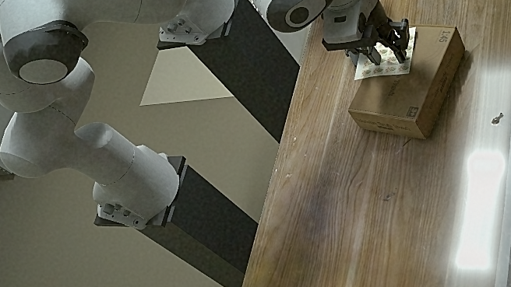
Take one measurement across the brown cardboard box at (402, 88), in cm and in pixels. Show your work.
True size ≈ 22.1 cm
Endpoints: (384, 132), (429, 24)
Size in the image = sqrt((429 - 384)^2 + (132 - 24)^2) = 117 px
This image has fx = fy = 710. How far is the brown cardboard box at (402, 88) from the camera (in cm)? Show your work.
Distance from the camera = focal length * true size / size in the image = 710 * 22.1 / 117 = 134.1 cm
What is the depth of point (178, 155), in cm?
290.3
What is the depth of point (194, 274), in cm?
256.2
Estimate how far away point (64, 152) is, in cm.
132.0
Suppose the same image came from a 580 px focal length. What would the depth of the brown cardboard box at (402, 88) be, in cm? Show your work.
Distance from the camera = focal length * true size / size in the image = 580 * 22.1 / 117 = 109.6 cm
